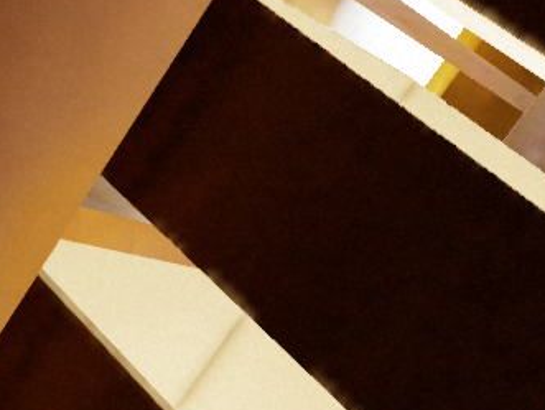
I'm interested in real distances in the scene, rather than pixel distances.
measured distance the spot at (509, 295) to the spot at (198, 254): 14.8 cm.
Euclidean the spot at (471, 257)–the spot at (127, 279): 32.1 cm.
viewer distance to the spot at (198, 254): 55.3 cm.
